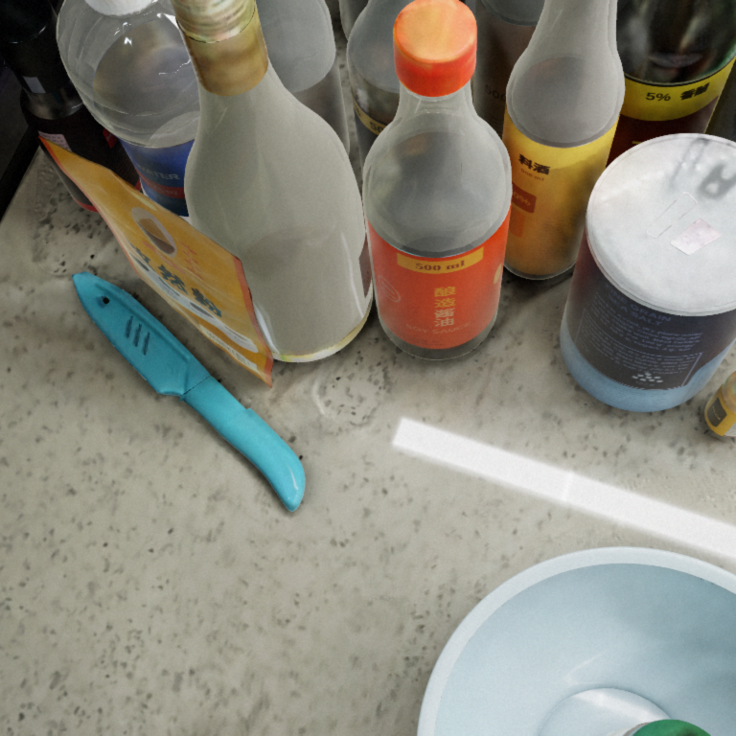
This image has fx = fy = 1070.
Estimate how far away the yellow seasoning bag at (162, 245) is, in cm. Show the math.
Actual size ≈ 13.9 cm
Endpoints: (38, 136), (261, 332)
Size in the image = sqrt((261 - 38)^2 + (332 - 136)^2) = 297 px
Depth = focal length * actual size / size in the image = 1070 * 13.9 / 297 = 50.1 cm
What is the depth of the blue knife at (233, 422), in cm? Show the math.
Actual size ≈ 8.9 cm
Endpoints: (196, 385), (303, 492)
Size in the image = sqrt((303 - 196)^2 + (492 - 385)^2) = 151 px
Depth = focal length * actual size / size in the image = 1070 * 8.9 / 151 = 63.1 cm
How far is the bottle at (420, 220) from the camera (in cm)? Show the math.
Actual size ≈ 6.5 cm
Endpoints: (365, 222), (509, 218)
Size in the image = sqrt((509 - 365)^2 + (222 - 218)^2) = 144 px
Depth = focal length * actual size / size in the image = 1070 * 6.5 / 144 = 48.3 cm
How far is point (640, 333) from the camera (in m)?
0.481
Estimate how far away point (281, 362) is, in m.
0.615
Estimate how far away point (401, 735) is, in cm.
53.5
